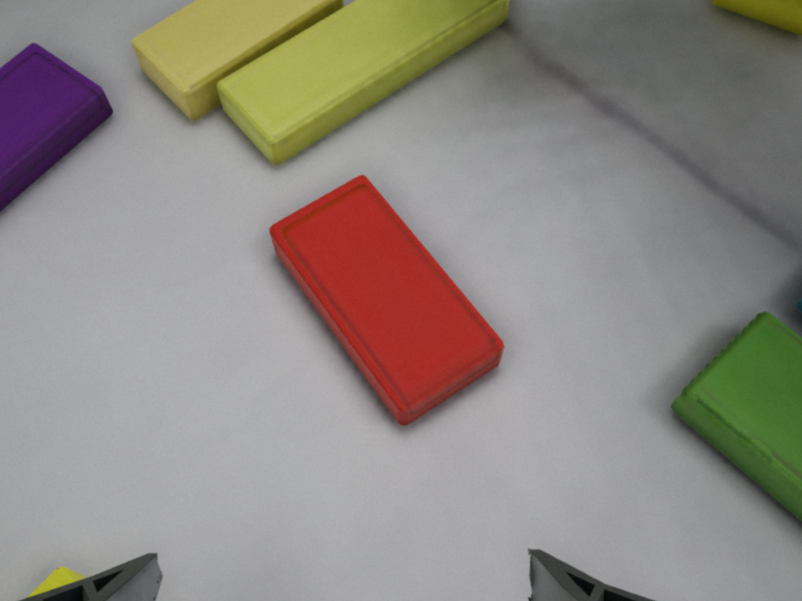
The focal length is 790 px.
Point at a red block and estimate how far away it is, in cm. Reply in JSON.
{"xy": [441, 346], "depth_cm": 18.8}
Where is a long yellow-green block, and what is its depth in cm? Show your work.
Position in the image: (278, 95)
Edges: (340, 9), (393, 92)
Size in pixels = √((393 − 340)² + (92 − 9)²) = 98 px
Physical size ≈ 3.0 cm
Distance from the camera = focal length × physical size ÷ size in pixels = 790 × 3.0 ÷ 98 = 24.2 cm
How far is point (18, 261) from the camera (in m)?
0.221
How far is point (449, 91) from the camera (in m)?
0.240
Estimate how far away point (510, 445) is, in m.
0.190
